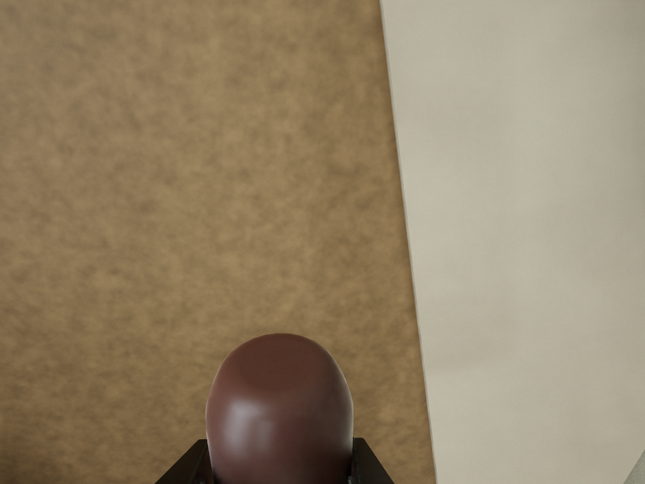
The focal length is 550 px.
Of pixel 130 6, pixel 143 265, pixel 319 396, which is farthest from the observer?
pixel 143 265

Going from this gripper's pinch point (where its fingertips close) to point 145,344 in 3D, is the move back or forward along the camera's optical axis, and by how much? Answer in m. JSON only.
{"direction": "forward", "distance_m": 0.035}

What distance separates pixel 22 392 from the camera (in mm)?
112

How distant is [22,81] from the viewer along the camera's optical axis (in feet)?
0.275

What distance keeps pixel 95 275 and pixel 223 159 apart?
1.31 inches

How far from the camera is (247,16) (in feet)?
0.272

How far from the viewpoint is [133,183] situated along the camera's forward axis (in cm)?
9.4

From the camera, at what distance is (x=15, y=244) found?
97mm

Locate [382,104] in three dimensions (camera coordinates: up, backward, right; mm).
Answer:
(23, -92, 10)

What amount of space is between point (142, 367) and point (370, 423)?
0.175 ft

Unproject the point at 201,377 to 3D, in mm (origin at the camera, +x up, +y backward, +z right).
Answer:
(-29, -115, -25)

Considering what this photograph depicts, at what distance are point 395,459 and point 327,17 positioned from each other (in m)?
0.102

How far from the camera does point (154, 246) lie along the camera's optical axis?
10.0 cm

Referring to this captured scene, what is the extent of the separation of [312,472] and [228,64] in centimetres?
6.1

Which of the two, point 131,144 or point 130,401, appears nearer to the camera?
point 131,144

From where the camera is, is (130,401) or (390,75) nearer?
(390,75)

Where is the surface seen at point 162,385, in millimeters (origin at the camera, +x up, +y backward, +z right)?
(-30, -115, -34)

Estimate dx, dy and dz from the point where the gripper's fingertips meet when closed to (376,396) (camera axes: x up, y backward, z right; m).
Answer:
(-0.006, -0.049, 0.017)

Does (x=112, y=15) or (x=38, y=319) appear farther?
(x=38, y=319)

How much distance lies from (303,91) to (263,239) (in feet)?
0.093

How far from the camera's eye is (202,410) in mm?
120

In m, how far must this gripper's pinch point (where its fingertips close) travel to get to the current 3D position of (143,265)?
0.046

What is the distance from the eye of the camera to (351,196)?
0.325 ft

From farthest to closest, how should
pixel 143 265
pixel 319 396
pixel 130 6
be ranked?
pixel 143 265
pixel 130 6
pixel 319 396

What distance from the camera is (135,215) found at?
0.096 m

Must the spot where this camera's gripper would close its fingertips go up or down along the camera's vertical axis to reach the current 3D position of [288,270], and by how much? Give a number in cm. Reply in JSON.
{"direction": "up", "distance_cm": 2.3}
